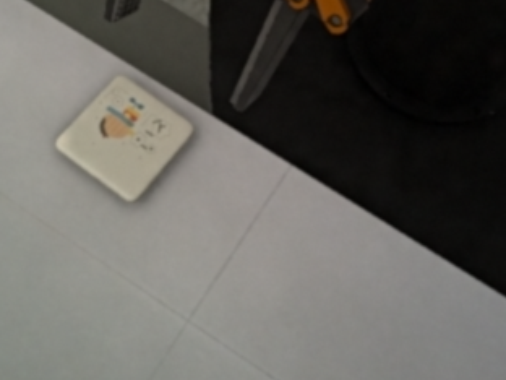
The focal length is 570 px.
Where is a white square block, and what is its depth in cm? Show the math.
Position in the image: (101, 143)
Opposite edges: (94, 177), (155, 97)
Apparent span = sqrt((155 - 94)^2 + (177 - 97)^2) = 101 px
True span ≈ 5.7 cm
Depth = focal length * true span / apparent span = 570 * 5.7 / 101 = 32.2 cm
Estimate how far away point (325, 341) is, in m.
0.295
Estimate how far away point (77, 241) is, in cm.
30.2
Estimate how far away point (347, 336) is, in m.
0.297
